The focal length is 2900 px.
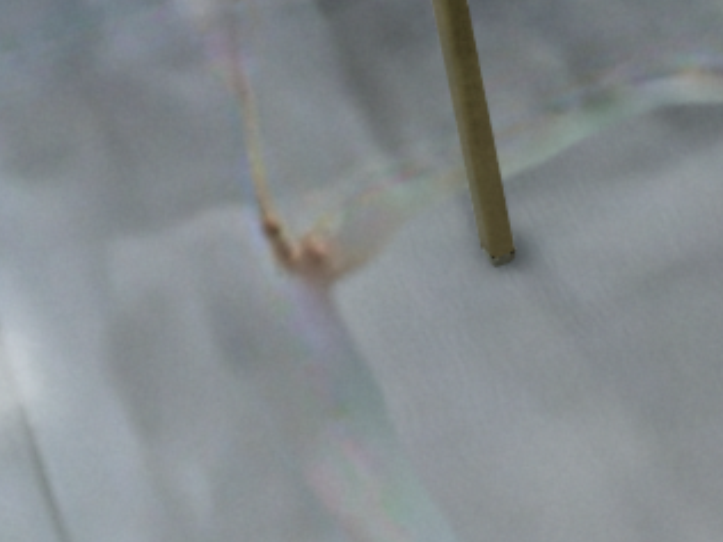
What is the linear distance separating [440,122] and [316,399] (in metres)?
0.329

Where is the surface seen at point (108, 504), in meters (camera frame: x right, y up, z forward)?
(-0.210, -0.194, 2.406)

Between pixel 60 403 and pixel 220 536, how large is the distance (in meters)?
0.193

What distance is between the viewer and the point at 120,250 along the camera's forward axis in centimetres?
256.9

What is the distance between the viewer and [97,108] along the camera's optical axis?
2.670 meters

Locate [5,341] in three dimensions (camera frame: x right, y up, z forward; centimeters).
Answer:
(-30.8, -6.1, 250.8)

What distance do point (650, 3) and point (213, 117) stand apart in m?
0.434

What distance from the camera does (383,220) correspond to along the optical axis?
8.499 feet

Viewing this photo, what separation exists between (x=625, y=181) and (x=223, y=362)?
0.410 m

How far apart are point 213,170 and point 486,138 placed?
0.278 metres

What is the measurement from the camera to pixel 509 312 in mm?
2529

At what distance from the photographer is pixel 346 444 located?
2.443 metres

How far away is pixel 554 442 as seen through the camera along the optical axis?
8.022 ft

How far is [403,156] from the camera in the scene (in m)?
2.636

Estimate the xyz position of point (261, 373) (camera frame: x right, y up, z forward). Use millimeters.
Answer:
(-85, -88, 2488)

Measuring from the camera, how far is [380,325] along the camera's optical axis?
8.265 feet

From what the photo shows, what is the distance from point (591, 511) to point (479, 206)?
29.6cm

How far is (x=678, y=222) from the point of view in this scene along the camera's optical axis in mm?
2590
